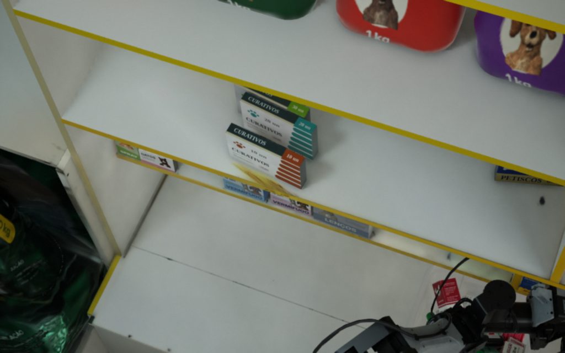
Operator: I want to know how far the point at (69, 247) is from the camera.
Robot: 2.43 m
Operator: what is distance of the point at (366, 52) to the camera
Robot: 1.58 m
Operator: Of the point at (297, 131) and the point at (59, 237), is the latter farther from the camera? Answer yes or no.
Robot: yes
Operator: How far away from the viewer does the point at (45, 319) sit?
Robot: 2.36 m
